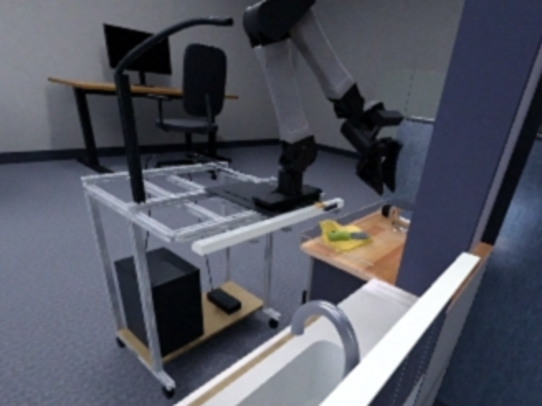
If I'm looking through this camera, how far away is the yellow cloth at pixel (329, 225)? 65.0 cm.
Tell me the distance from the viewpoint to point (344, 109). 80.1 cm.
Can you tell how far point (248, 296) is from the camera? 129.7 cm.
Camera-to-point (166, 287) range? 93.0 cm.
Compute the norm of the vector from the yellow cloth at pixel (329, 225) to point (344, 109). 31.6 cm.
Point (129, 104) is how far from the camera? 72.4 cm.
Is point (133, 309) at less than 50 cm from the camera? No.
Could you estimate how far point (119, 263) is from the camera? 101.9 cm.
